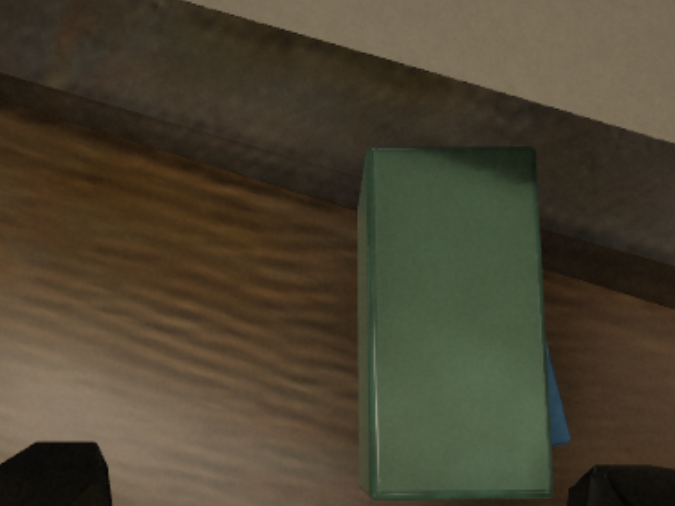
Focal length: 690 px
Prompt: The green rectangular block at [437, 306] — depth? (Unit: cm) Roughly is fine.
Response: It's 12 centimeters away.

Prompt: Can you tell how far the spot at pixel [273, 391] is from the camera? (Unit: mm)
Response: Roughly 169 millimeters.

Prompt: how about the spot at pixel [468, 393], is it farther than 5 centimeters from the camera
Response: yes

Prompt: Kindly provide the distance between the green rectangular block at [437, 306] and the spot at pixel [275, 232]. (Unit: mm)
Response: It's about 76 millimeters.

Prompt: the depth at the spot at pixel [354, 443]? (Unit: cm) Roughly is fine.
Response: Somewhere near 17 centimeters.

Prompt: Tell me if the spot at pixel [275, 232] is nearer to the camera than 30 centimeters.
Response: yes

